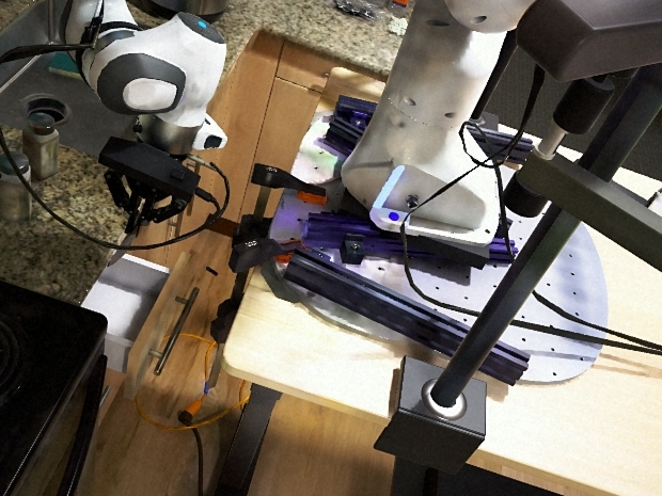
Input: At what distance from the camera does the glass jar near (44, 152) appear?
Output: 1220mm
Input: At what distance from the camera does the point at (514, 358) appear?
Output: 799mm
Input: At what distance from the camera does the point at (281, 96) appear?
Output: 2048mm
